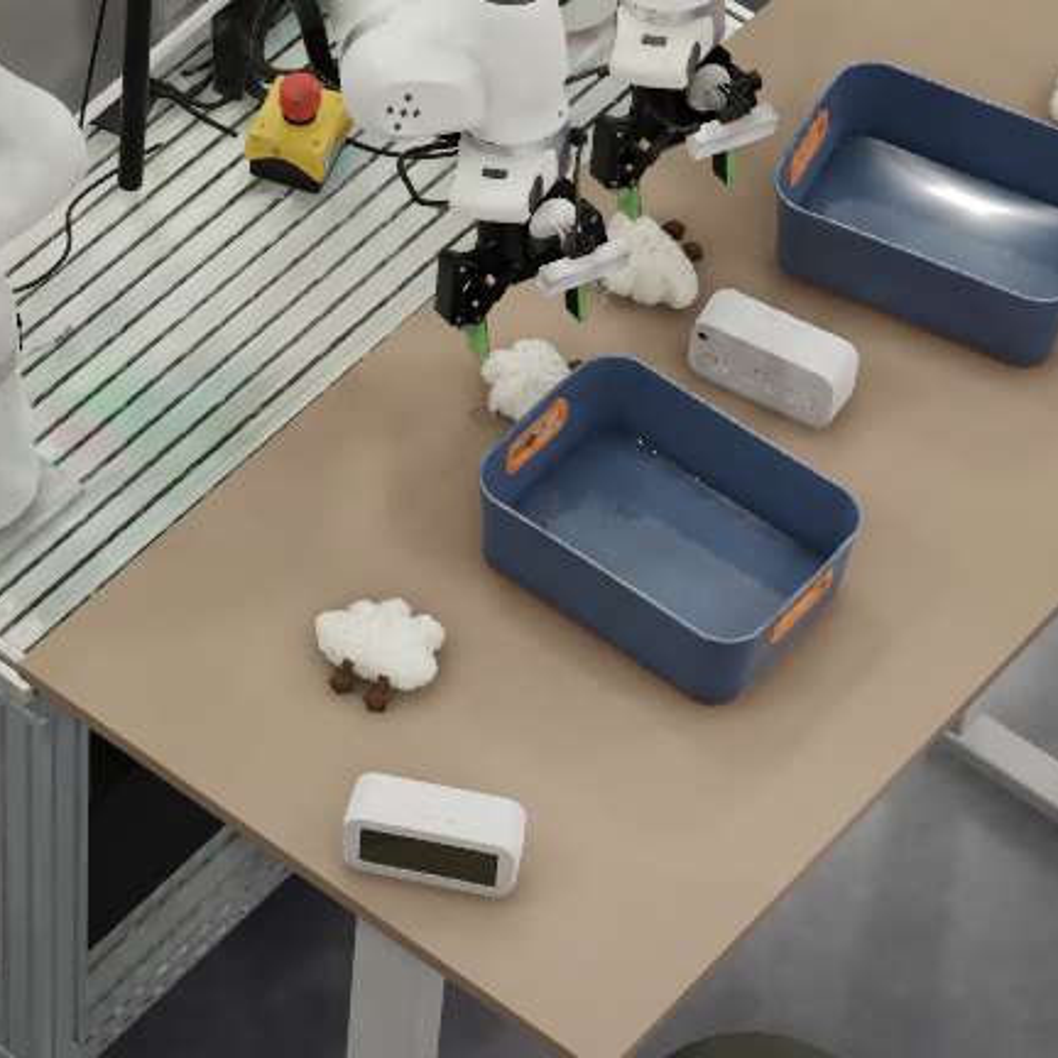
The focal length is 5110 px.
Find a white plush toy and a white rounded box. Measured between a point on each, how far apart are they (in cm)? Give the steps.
White plush toy: pixel (402, 645), depth ~ 406.6 cm
White rounded box: pixel (789, 368), depth ~ 425.0 cm
Difference in the image plane ~ 39.1 cm
Depth difference = 425.0 - 406.6 = 18.4 cm
Distance = sqrt(difference in the image plane**2 + depth difference**2) = sqrt(39.1**2 + 18.4**2) = 43.2 cm
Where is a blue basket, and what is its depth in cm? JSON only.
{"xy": [1017, 238], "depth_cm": 442.7}
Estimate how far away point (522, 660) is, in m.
4.113
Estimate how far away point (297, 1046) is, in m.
4.917
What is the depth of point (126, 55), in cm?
448.1
